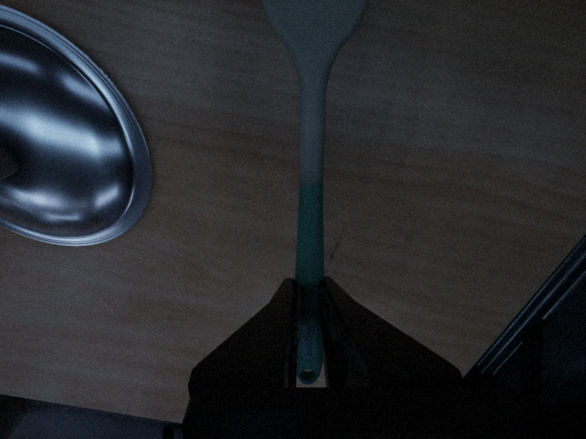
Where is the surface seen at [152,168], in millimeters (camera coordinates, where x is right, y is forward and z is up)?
(-85, 203, 31)

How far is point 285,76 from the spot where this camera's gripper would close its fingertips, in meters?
0.11

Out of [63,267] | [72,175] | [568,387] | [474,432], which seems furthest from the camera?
[568,387]

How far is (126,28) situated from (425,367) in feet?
0.62

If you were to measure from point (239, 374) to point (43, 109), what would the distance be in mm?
176

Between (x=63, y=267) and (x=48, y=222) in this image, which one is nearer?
(x=48, y=222)

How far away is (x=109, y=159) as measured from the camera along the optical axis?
0.624 ft

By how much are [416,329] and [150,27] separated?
26.8 cm

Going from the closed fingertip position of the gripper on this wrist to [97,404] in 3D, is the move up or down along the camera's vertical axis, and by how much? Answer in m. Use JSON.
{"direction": "down", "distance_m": 0.169}

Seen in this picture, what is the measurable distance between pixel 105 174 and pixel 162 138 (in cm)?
4.0

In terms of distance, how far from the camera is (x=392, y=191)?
0.20m

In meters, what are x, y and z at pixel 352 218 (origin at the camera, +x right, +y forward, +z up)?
(0.038, 0.214, 0.001)

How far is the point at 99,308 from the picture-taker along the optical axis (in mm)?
278

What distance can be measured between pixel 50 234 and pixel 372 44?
0.784 ft

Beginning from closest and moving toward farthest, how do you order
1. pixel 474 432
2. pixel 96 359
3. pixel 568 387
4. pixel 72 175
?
1. pixel 474 432
2. pixel 72 175
3. pixel 96 359
4. pixel 568 387

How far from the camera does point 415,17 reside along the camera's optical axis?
0.500 ft

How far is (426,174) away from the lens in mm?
194

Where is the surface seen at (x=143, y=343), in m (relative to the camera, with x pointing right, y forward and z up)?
(-0.134, 0.301, -0.112)

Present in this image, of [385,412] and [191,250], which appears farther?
[191,250]

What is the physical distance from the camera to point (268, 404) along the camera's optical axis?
2.61 inches

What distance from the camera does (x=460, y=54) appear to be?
0.16 m

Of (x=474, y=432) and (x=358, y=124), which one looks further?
(x=358, y=124)

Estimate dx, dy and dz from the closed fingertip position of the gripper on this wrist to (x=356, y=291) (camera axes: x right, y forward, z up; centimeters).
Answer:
(4.0, 9.8, -2.1)

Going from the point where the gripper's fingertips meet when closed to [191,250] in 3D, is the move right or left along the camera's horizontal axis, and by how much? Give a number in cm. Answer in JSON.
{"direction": "left", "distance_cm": 7.9}

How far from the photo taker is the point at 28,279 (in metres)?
0.26

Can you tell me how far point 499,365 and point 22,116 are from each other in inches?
57.22

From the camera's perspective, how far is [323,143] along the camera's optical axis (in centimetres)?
11.7
